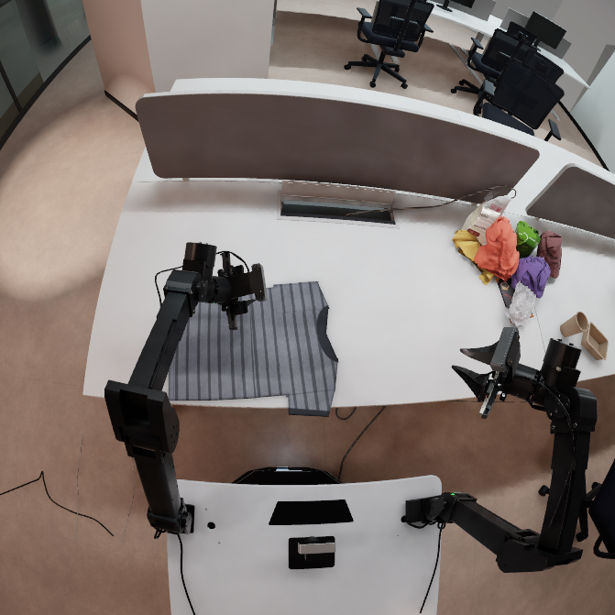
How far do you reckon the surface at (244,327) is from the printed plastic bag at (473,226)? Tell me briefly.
My estimate is 31.5 inches.
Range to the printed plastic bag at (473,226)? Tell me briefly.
Roughly 39.8 inches from the viewpoint.
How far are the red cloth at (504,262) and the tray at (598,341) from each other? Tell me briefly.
~23.4 inches
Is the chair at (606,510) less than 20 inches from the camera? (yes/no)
No
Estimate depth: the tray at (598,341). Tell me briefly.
Roughly 39.1 inches from the viewpoint.
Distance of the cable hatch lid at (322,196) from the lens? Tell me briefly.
About 41.1 inches.
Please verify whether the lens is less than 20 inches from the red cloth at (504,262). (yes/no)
No
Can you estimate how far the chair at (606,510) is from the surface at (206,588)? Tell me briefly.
About 69.6 inches apart.
